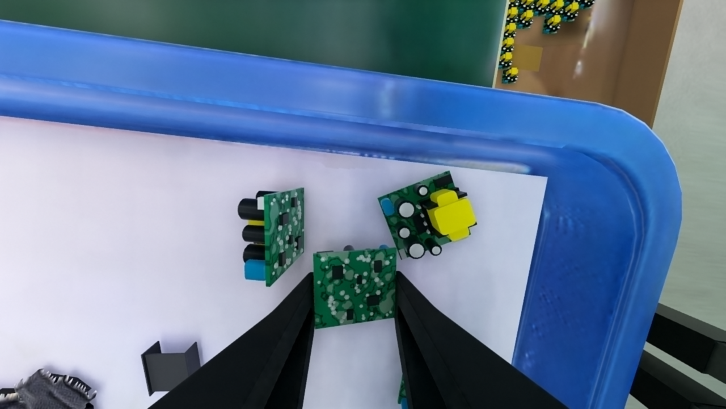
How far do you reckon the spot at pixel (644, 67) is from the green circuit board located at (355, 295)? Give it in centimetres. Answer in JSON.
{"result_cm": 79.6}

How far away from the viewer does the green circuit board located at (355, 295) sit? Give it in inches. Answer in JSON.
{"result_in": 3.9}

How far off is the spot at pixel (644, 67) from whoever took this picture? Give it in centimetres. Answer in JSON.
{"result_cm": 49.7}

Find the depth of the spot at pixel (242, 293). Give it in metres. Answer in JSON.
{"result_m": 0.120}

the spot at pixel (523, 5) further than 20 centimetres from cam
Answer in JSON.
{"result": true}

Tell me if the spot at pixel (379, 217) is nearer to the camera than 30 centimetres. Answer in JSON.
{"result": true}

